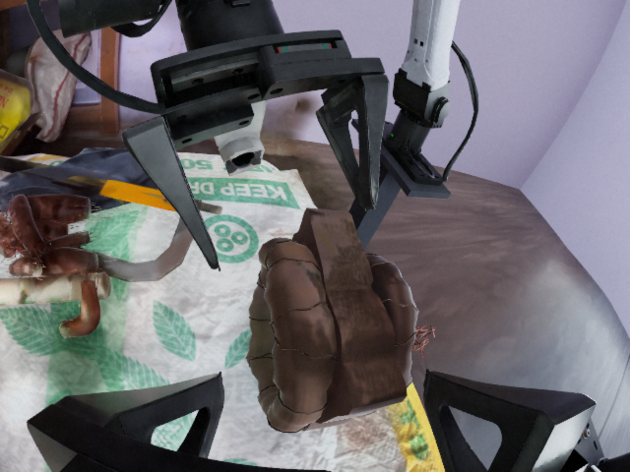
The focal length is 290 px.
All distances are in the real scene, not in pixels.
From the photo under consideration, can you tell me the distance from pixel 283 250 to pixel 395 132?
0.395 metres

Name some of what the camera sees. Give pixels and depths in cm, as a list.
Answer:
- dark brown motor stator (301, 360): 10.3 cm

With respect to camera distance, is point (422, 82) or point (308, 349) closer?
point (308, 349)

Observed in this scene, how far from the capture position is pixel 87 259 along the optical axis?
0.180 meters

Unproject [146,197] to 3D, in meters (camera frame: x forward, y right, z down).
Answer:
(0.255, -0.173, -0.040)

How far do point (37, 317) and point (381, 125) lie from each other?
299mm

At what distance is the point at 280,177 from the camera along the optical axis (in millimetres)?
363

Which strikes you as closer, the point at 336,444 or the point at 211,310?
the point at 336,444

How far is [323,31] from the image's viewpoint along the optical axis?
12.1cm

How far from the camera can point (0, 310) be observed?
0.137 meters

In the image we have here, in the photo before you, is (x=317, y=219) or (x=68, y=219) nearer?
(x=317, y=219)

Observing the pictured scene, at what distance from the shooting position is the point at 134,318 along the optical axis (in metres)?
0.189

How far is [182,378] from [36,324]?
0.141 metres

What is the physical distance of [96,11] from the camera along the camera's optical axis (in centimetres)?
8.2

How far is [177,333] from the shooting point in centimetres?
19.4

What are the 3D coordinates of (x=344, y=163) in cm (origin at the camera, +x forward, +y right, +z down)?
(17.7, 1.9, -4.6)

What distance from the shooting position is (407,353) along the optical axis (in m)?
0.125
